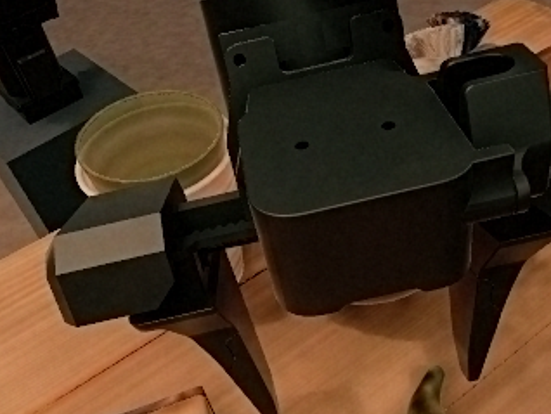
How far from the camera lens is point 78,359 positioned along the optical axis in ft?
1.193

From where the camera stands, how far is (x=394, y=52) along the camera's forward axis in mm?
158

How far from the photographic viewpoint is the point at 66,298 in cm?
17.6

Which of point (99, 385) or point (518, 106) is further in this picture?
point (99, 385)

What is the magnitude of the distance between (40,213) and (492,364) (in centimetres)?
44.3

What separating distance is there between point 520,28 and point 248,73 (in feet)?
1.644

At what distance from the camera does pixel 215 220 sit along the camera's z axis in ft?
0.649

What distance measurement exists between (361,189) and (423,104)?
33mm

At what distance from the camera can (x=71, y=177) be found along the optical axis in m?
0.582

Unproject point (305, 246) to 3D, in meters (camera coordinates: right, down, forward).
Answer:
(0.006, 0.008, 0.119)

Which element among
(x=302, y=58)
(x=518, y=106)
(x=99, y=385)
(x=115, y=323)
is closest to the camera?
(x=518, y=106)

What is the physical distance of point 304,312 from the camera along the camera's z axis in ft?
0.434

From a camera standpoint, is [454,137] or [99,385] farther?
[99,385]

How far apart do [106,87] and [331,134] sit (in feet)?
1.682

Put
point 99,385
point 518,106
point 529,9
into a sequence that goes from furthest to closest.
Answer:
1. point 529,9
2. point 99,385
3. point 518,106

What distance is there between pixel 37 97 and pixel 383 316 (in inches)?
15.37

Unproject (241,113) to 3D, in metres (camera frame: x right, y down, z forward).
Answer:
(-0.009, -0.025, 0.161)

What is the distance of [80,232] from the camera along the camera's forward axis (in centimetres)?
17.9

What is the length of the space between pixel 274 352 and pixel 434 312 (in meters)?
0.101

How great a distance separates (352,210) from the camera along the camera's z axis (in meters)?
0.115

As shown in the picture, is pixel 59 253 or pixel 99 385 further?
pixel 99 385

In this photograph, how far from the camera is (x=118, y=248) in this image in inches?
6.88

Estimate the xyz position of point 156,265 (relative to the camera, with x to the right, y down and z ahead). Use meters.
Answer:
(-0.035, 0.018, 0.174)
